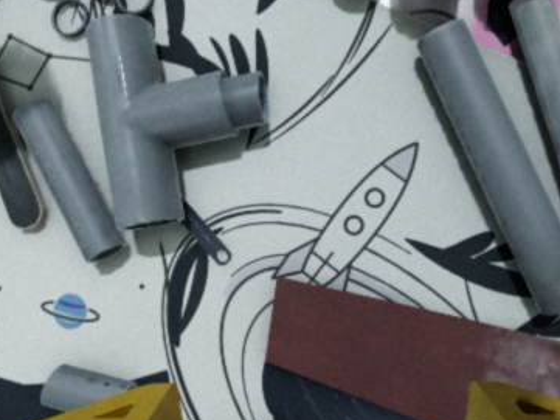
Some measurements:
- How long is the grey pipe seen at [51, 144] at its longest point (mm)?
= 91
- Please report the distance between the lens and the grey pipe seen at [51, 144]. In mm, please.
= 265
